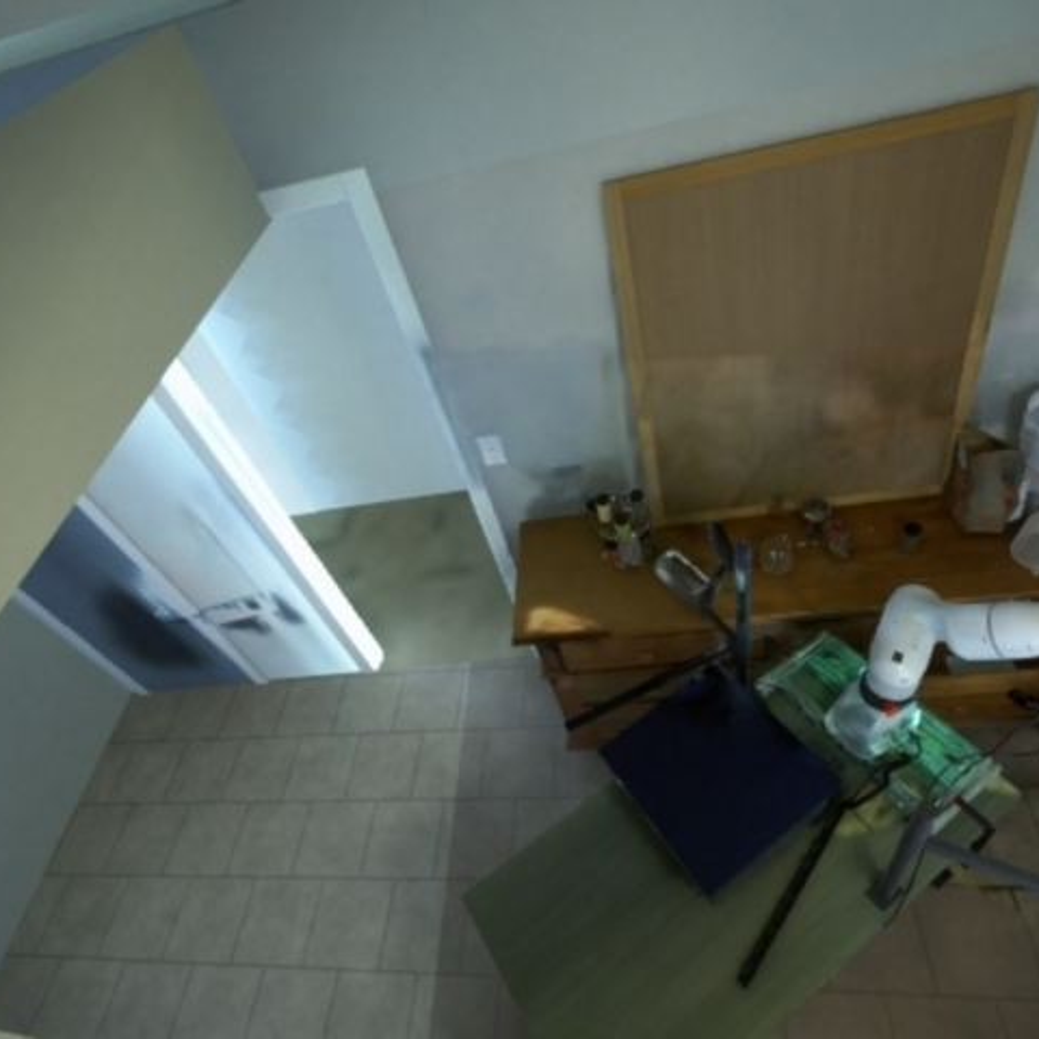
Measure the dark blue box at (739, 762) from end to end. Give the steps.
Actual size: about 39.5 cm
Endpoints: (653, 828), (786, 727)
Apparent size = sqrt((786 - 653)^2 + (828 - 727)^2) = 167 px
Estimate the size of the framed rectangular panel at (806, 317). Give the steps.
Actual size: about 90.9 cm
Endpoints: (623, 344), (997, 289)
Apparent size = sqrt((997 - 623)^2 + (344 - 289)^2) = 378 px
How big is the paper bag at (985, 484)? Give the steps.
Actual size: about 26.3 cm
Endpoints: (974, 529), (997, 437)
Apparent size = sqrt((997 - 974)^2 + (529 - 437)^2) = 95 px
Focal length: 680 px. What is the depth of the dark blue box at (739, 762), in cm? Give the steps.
Distance = focal length * actual size / apparent size = 680 * 39.5 / 167 = 160.8 cm
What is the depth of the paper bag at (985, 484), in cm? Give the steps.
Distance = focal length * actual size / apparent size = 680 * 26.3 / 95 = 188.3 cm
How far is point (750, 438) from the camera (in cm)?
199.4
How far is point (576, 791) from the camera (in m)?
2.603
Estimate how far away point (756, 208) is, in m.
1.576
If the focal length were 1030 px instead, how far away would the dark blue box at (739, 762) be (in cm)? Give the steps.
Distance = focal length * actual size / apparent size = 1030 * 39.5 / 167 = 243.6 cm
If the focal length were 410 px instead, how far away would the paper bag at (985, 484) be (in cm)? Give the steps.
Distance = focal length * actual size / apparent size = 410 * 26.3 / 95 = 113.5 cm
